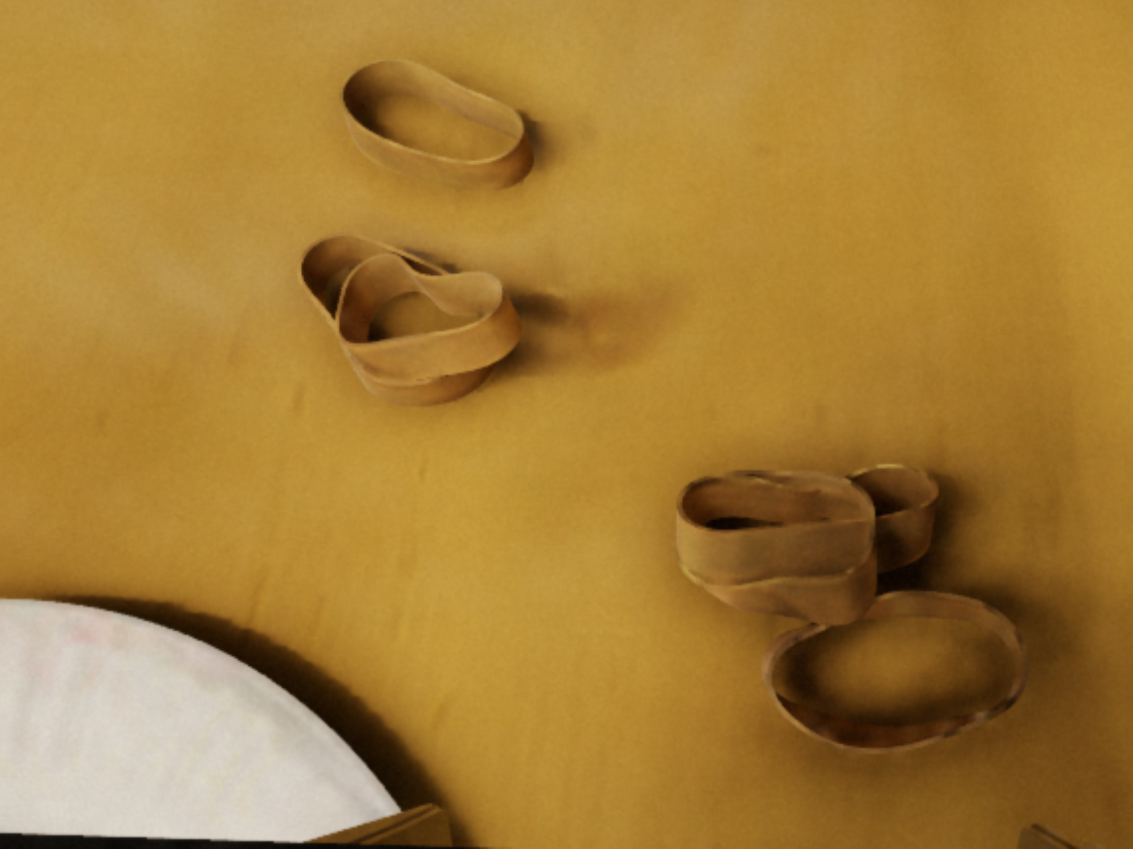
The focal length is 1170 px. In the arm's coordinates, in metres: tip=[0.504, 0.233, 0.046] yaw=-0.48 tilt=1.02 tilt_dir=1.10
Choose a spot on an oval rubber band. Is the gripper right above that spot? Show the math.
Oval rubber band: at (874, 736)
Going straight down, the gripper lands: below the picture
Gap right in the picture ≈ 0.026 m
Gap up in the picture ≈ 0.028 m
Picture right, in the arm's axes = (cos(yaw), sin(yaw)) = (cos(-0.48), sin(-0.48)) = (0.887, -0.462)
Picture up, in the arm's axes = (-sin(yaw), cos(yaw)) = (0.462, 0.887)
Move = gap right × picture right + gap up × picture up = 0.026 × (0.887, -0.462) + 0.028 × (0.462, 0.887) = (0.036, 0.013) m
New position = tip + move = (0.504, 0.233) + (0.036, 0.013) = (0.540, 0.246) m
Distance to move = √(0.036² + 0.013²) = 0.038 m
Lined up (within 0.02 m)? 0.038 ≥ 0.02, so no
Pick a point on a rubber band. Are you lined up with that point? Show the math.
Rubber band: at (838, 590)
Going straight down, the gripper lands: below the picture
Gap right in the picture ≈ 0.018 m
Gap up in the picture ≈ 0.050 m
Picture right, in the arm's axes = (cos(yaw), sin(yaw)) = (cos(-0.48), sin(-0.48)) = (0.887, -0.462)
Picture up, in the arm's axes = (-sin(yaw), cos(yaw)) = (0.462, 0.887)
Move = gap right × picture right + gap up × picture up = 0.018 × (0.887, -0.462) + 0.050 × (0.462, 0.887) = (0.039, 0.036) m
New position = tip + move = (0.504, 0.233) + (0.039, 0.036) = (0.543, 0.269) m
Distance to move = √(0.039² + 0.036²) = 0.053 m
Lined up (within 0.02 m)? 0.053 ≥ 0.02, so no
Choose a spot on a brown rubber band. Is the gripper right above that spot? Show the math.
Brown rubber band: at (463, 102)
Going straight down, the gripper lands: below the picture
Gap right in the picture ≈ -0.074 m
Gap up in the picture ≈ 0.186 m
Picture right, in the arm's axes = (cos(yaw), sin(yaw)) = (cos(-0.48), sin(-0.48)) = (0.887, -0.462)
Picture up, in the arm's axes = (-sin(yaw), cos(yaw)) = (0.462, 0.887)
Move = gap right × picture right + gap up × picture up = -0.074 × (0.887, -0.462) + 0.186 × (0.462, 0.887) = (0.020, 0.199) m
New position = tip + move = (0.504, 0.233) + (0.020, 0.199) = (0.524, 0.432) m
Distance to move = √(0.020² + 0.199²) = 0.200 m
Lined up (within 0.02 m)? 0.200 ≥ 0.02, so no
